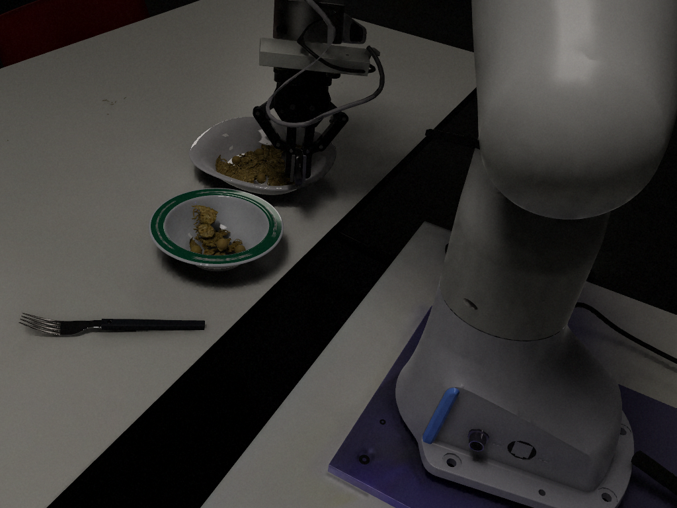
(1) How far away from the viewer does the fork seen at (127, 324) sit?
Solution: Roughly 713 millimetres
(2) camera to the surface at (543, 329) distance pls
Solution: Roughly 497 millimetres
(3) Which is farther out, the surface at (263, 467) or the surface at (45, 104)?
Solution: The surface at (45, 104)
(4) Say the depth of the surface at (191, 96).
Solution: Roughly 1200 millimetres
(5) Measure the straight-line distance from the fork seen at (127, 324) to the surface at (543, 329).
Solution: Roughly 445 millimetres
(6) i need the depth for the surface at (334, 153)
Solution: Roughly 1005 millimetres
